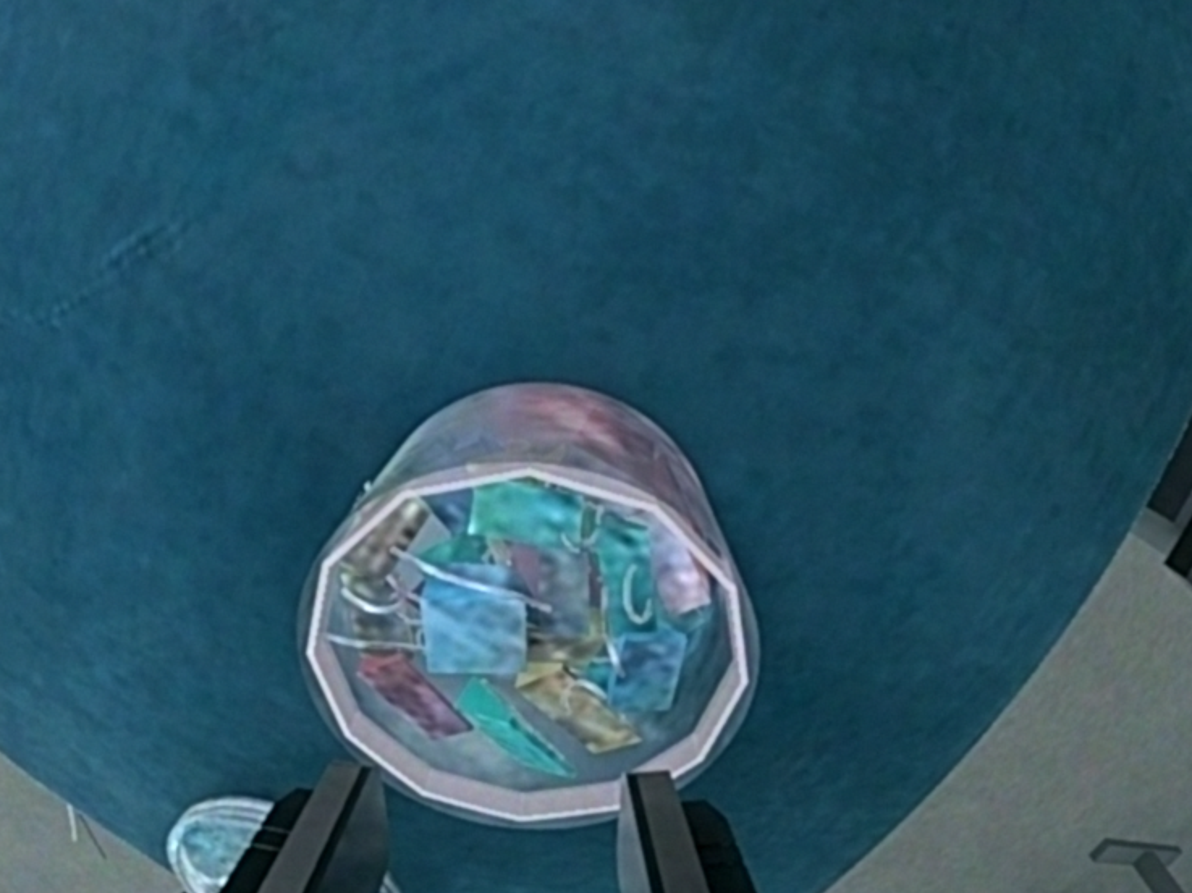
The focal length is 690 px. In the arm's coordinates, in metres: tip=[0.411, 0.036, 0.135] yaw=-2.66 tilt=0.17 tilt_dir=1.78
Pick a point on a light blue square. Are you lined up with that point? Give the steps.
Light blue square: at (490, 622)
Spot straight below the gripper: (532, 595)
Gap right in the image ~ -0.009 m
Gap up in the image ~ 0.002 m
Image right, in the arm's axes = (cos(yaw), sin(yaw)) = (cos(-2.66), sin(-2.66)) = (-0.886, -0.463)
Image up, in the arm's axes = (-sin(yaw), cos(yaw)) = (0.463, -0.886)
Move = gap right * image right + gap up * image up = -0.009 * (-0.886, -0.463) + 0.002 * (0.463, -0.886) = (0.009, 0.002) m
New position = tip + move = (0.411, 0.036) + (0.009, 0.002) = (0.420, 0.038) m
Length of the move = sqrt(0.009**2 + 0.002**2) = 0.009 m
Lined up (within 0.02 m)? 0.009 < 0.02, so yes
